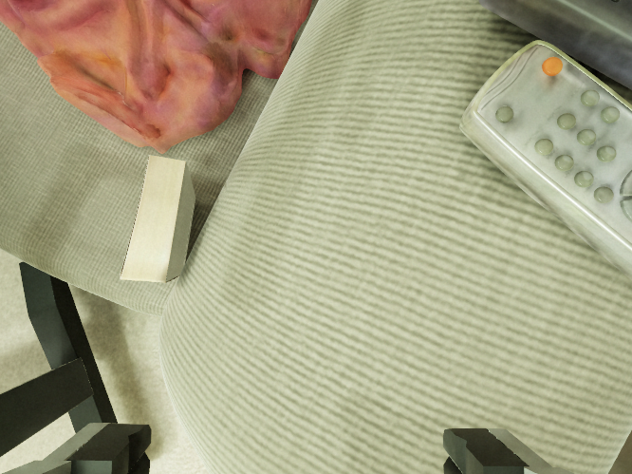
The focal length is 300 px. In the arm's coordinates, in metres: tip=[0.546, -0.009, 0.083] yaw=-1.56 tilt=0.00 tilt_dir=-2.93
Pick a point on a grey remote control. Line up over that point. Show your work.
Grey remote control: pixel (601, 169)
Where the gripper would land: (296, 351)
Error right in the image ≈ 0.124 m
Error up in the image ≈ 0.090 m
Image right, in the arm's axes = (cos(yaw), sin(yaw)) = (cos(-1.56), sin(-1.56)) = (0.011, -1.000)
Image up, in the arm's axes = (-sin(yaw), cos(yaw)) = (1.000, 0.011)
Move = error right × image right + error up × image up = 0.124 × (0.011, -1.000) + 0.090 × (1.000, 0.011) = (0.091, -0.123) m
Goal = tip + move = (0.546, -0.009) + (0.091, -0.123) = (0.637, -0.132) m
Distance to move = √(0.091² + (-0.123)²) = 0.153 m
Lined up already (within 0.02 m)? 0.153 ≥ 0.02, so no
